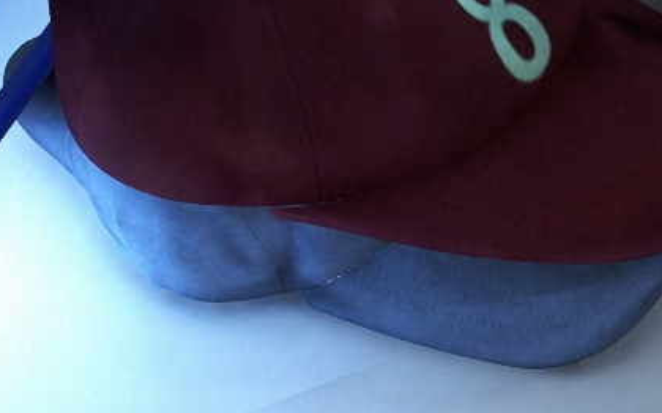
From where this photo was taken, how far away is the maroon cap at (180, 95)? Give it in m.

Maybe 1.34 metres.

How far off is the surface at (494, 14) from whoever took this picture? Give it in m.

Roughly 1.36 metres.

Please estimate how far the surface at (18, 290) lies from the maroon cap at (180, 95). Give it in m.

Just about 0.13 metres.

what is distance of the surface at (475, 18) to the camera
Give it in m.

Depth: 1.35 metres.

